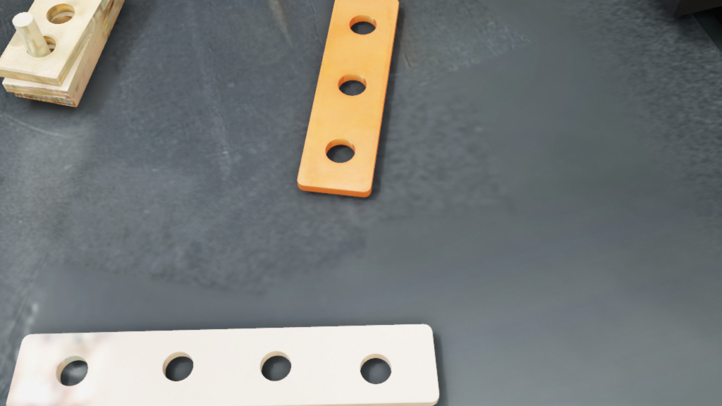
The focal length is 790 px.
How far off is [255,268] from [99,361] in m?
0.066

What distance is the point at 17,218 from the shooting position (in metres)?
0.317

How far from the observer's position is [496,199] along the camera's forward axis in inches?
12.62

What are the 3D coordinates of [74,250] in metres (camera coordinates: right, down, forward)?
(-0.112, 0.019, 0.310)

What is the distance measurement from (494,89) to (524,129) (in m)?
0.025

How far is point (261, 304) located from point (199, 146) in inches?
3.13

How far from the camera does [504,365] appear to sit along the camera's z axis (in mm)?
284

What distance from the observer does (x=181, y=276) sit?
303mm

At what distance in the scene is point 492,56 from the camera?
0.361m

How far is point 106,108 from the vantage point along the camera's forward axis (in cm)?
34.7

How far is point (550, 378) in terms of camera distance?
0.922 ft

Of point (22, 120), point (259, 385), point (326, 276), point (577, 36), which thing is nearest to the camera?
point (259, 385)

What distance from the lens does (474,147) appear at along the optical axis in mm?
334

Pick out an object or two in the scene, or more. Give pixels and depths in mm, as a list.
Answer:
- orange flat strip (366, 65): 352 mm
- wooden strip (48, 90): 334 mm

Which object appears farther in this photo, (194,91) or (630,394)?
(194,91)

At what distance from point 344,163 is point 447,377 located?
0.318 feet

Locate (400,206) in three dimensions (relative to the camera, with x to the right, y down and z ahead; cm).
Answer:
(1.6, 0.1, 31.9)

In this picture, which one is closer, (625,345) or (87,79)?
(625,345)
